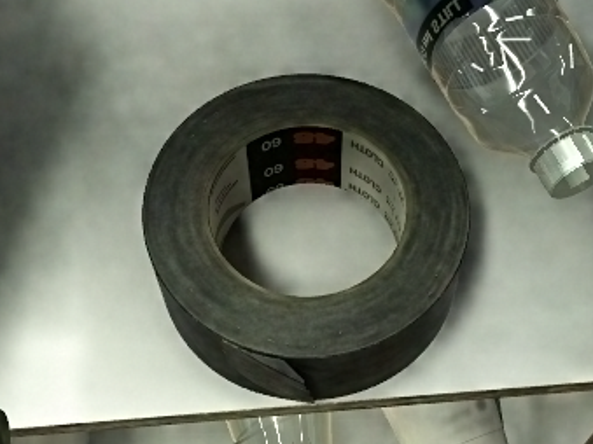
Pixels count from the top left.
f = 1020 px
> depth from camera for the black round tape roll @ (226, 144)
16.3 inches, roughly.
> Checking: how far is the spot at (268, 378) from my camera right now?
The spot at (268, 378) sits about 15.3 inches away.
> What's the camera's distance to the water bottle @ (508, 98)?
Depth: 16.4 inches.
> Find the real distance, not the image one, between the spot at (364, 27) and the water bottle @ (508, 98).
~4.3 inches
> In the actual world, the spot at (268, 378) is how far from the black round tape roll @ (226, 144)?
That's roughly 3.8 inches.
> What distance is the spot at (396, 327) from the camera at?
It's about 14.8 inches away.
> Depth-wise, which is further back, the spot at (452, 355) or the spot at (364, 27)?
The spot at (364, 27), it's more distant.
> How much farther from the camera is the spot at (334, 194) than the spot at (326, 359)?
3.4 inches.
